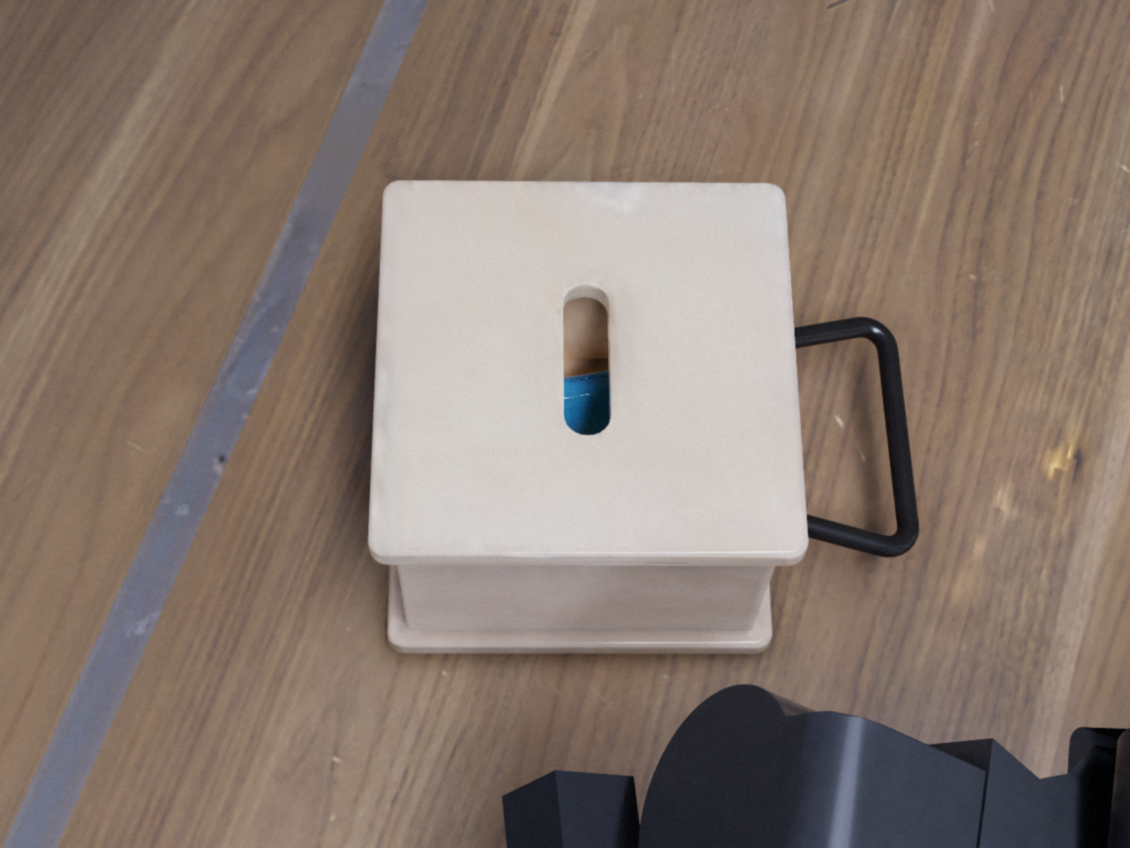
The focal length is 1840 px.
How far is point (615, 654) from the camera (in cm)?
72.4
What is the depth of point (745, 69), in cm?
84.6
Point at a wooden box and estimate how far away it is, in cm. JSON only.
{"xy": [709, 431], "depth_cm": 64.3}
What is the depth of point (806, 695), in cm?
71.9
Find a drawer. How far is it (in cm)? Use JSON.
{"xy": [881, 336], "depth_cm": 73.2}
